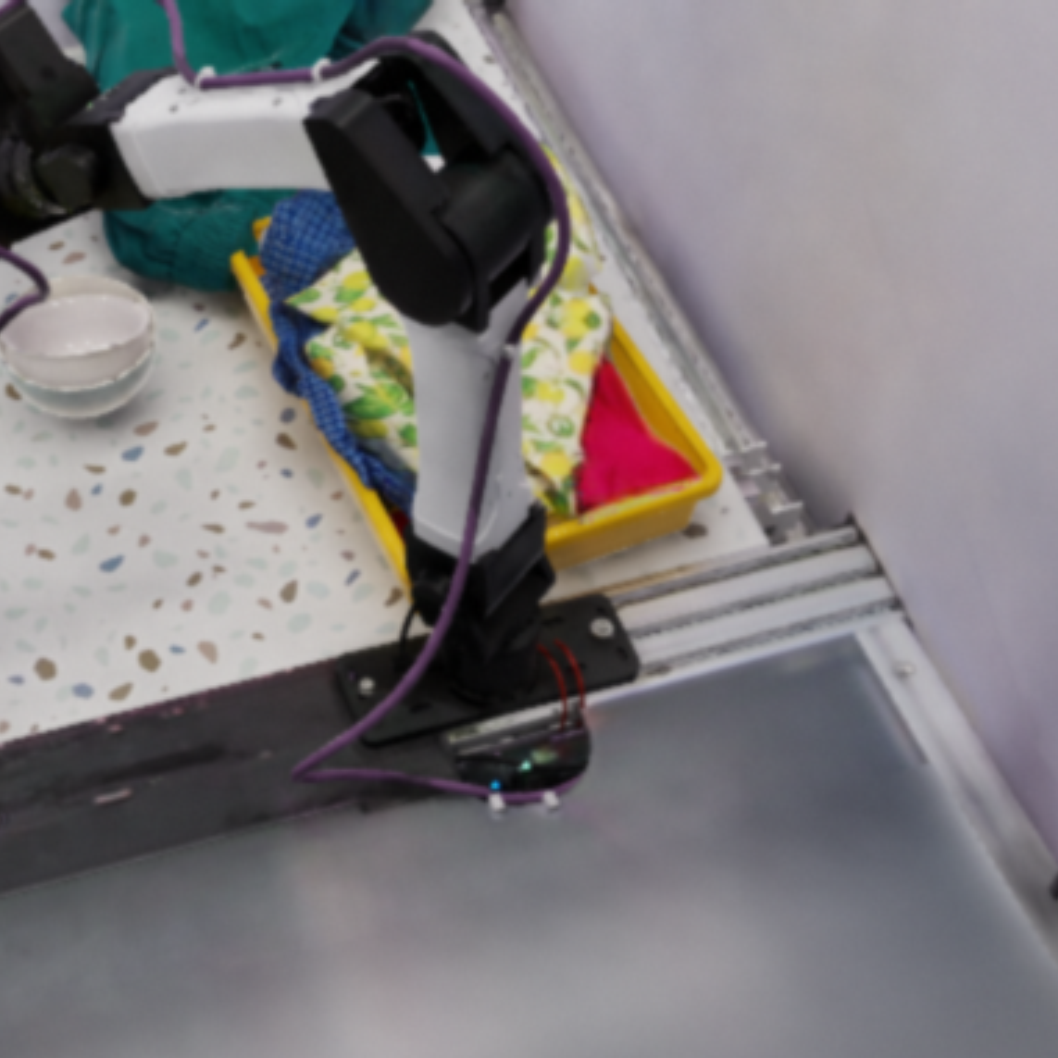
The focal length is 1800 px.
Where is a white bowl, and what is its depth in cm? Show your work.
Location: (70, 356)
Endpoints: (0, 341), (146, 341)
Size in the image = 146 − 0 = 146 px
True size ≈ 10.7 cm
Depth = focal length × true size / size in the image = 1800 × 10.7 / 146 = 131.9 cm
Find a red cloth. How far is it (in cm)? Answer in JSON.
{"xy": [637, 459], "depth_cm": 124.1}
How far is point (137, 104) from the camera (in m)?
1.03
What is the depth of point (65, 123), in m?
1.06
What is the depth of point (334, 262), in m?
1.36
